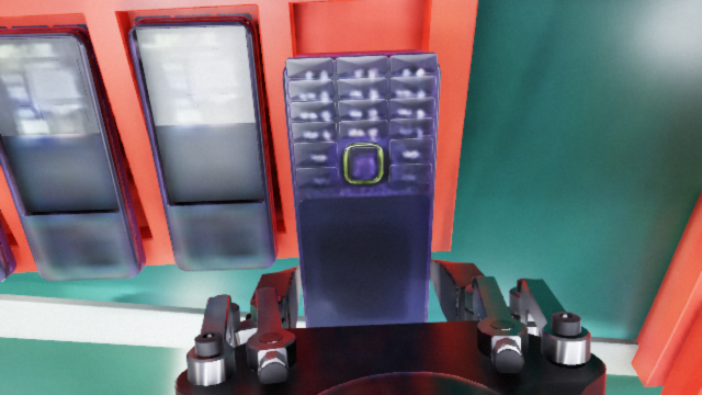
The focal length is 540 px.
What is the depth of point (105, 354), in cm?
38.2
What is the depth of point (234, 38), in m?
0.232
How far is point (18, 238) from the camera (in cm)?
28.4
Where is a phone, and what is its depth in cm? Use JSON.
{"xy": [371, 185], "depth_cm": 20.1}
